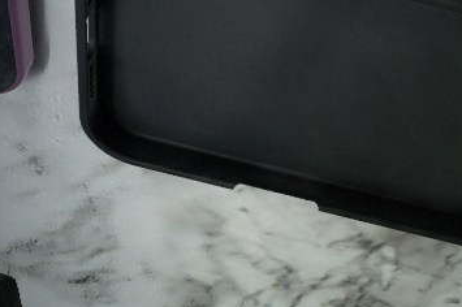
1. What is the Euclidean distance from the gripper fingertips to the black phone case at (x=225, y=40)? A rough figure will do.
0.07 m
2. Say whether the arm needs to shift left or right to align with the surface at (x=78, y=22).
left
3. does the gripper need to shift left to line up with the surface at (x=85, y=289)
yes
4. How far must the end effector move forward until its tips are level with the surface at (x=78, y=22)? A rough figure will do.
0.06 m
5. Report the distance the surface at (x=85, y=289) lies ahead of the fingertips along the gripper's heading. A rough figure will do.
0.09 m
